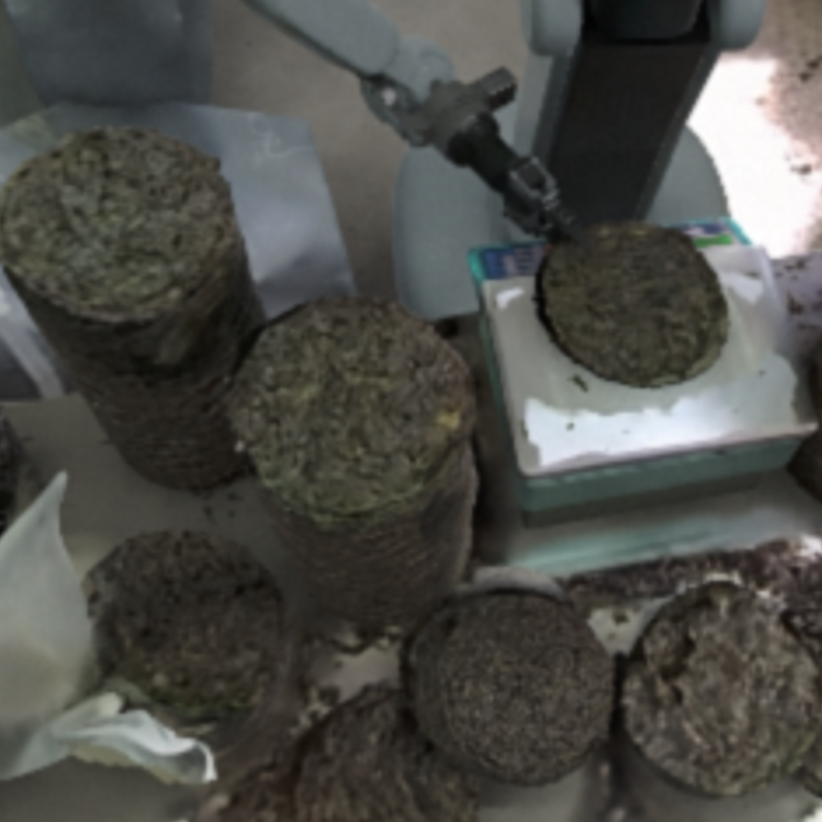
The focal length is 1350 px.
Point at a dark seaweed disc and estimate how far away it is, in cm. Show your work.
Pixel: (631, 320)
Opposite edges: (535, 317), (723, 294)
Size in pixels = √((723 - 535)² + (317 - 294)²) = 189 px
Real size ≈ 20.8 cm
Distance from the camera = focal length × real size / size in pixels = 1350 × 20.8 / 189 = 148.6 cm
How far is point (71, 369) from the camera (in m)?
1.297
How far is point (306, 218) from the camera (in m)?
2.115
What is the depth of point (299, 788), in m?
1.365
